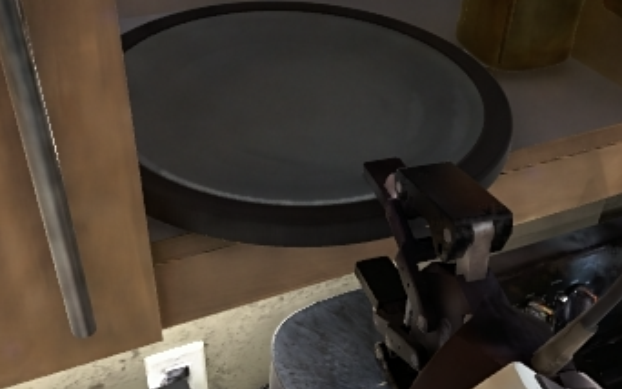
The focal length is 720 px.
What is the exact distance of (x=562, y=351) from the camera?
254 mm

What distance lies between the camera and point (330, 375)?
0.779m

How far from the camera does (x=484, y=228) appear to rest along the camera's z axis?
0.290 m

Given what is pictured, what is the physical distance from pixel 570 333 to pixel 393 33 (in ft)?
1.267

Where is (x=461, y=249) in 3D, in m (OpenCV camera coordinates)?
(0.061, 0.023, 0.292)

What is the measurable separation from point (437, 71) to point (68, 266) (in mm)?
327

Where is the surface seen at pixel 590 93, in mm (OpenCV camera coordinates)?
(215, -76, 564)

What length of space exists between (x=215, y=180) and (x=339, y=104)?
0.412 feet

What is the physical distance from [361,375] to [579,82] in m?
0.385

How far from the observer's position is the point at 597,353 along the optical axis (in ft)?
3.431

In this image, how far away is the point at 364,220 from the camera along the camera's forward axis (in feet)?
1.292

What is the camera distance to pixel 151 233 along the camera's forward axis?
40.4cm

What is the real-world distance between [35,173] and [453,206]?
171mm

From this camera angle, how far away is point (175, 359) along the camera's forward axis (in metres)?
0.849

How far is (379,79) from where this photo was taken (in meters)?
0.545

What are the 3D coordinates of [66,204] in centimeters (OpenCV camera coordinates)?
(-10.5, 0.5, 31.3)

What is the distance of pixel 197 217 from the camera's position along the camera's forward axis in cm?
39.5
